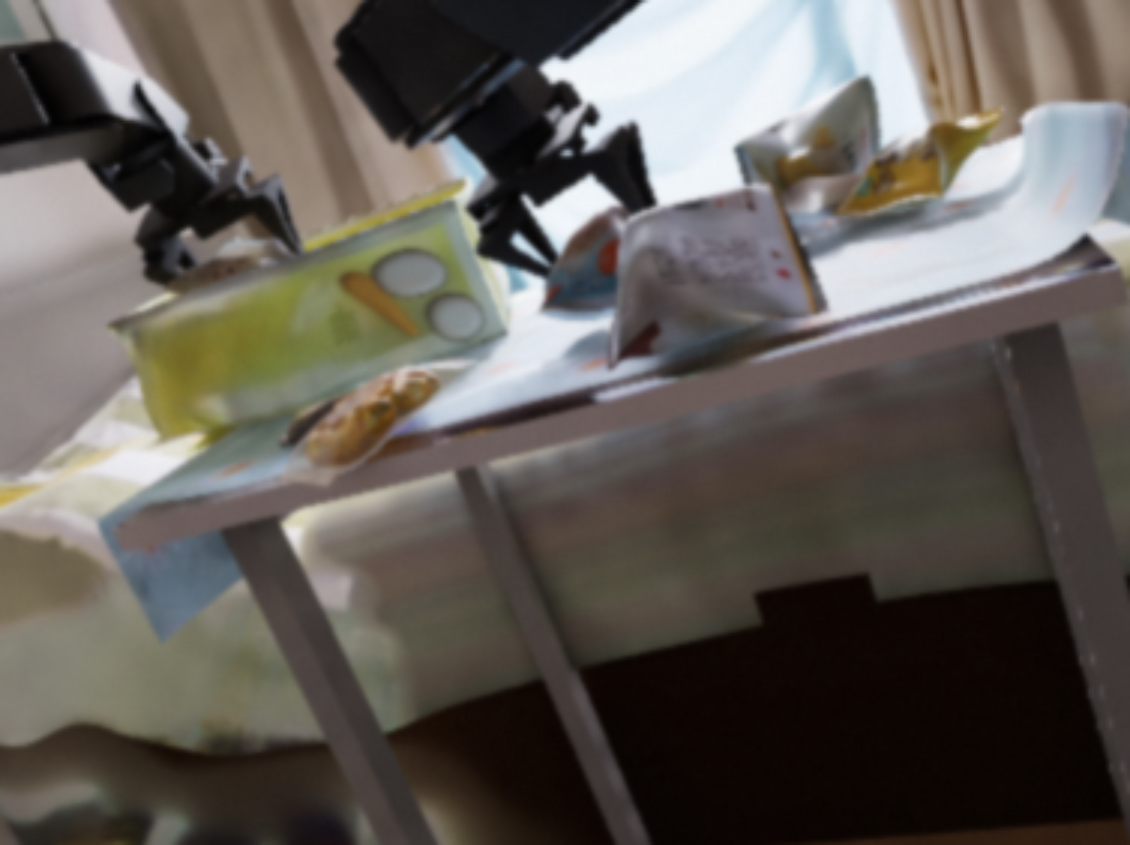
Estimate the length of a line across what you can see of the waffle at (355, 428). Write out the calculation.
Physical size ≈ 11.4 cm
Edges: (294, 481), (435, 359)
Size in the image = sqrt((435 - 294)^2 + (481 - 359)^2) = 186 px
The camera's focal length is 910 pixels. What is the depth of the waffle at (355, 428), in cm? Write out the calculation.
Distance from the camera = focal length * physical size / size in the image = 910 * 11.4 / 186 = 55.8 cm
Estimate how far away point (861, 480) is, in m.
0.916
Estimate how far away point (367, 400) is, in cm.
56.8
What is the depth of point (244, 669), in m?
1.133
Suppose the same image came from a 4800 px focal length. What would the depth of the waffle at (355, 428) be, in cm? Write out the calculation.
Distance from the camera = focal length * physical size / size in the image = 4800 * 11.4 / 186 = 294.2 cm
